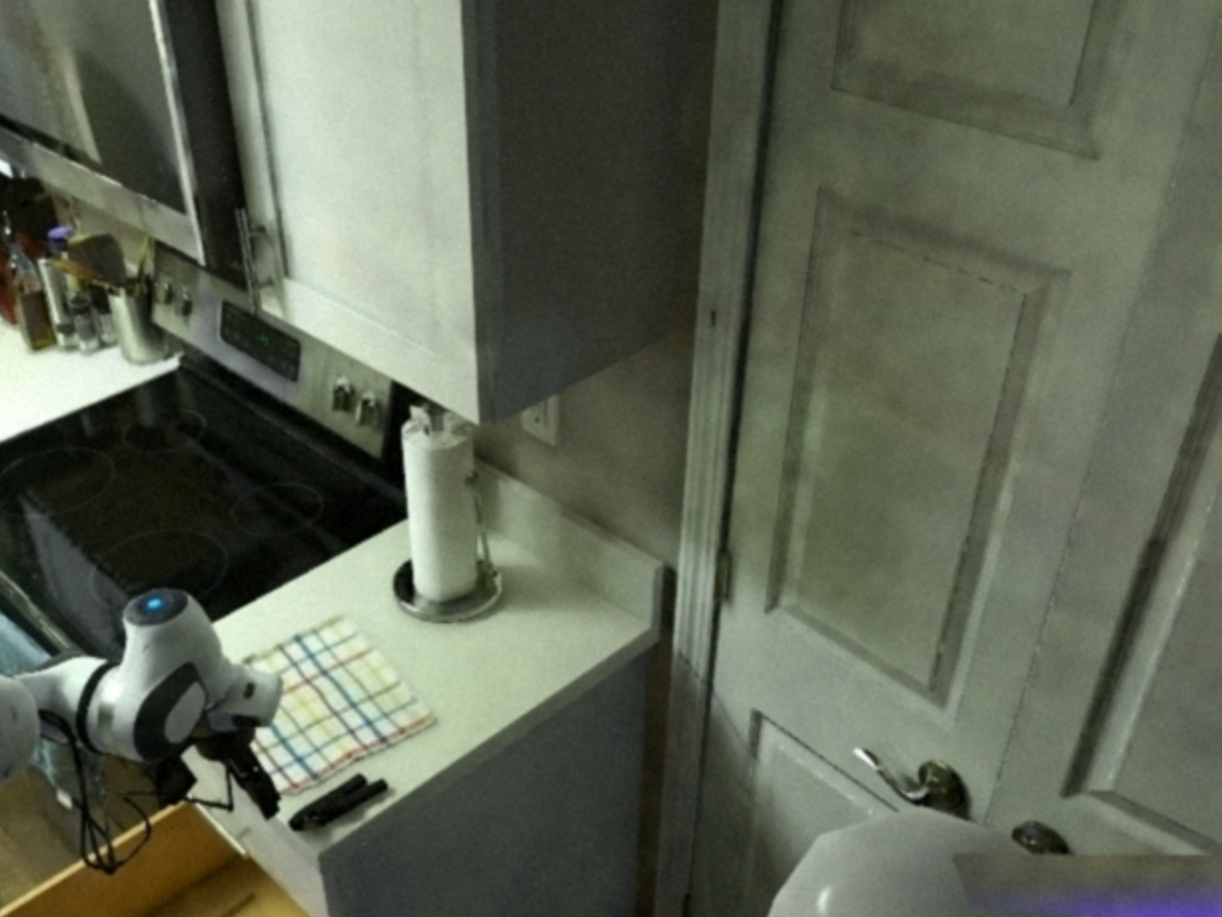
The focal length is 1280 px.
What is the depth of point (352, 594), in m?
2.030
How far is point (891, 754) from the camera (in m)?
1.678
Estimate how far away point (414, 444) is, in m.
1.824
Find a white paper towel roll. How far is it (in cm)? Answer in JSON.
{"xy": [446, 576], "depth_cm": 195.0}
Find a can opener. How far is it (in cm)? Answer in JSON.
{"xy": [340, 800], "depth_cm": 165.4}
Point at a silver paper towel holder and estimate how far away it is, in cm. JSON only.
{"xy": [428, 608], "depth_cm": 196.6}
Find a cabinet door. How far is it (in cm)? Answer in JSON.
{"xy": [322, 172], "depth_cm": 154.5}
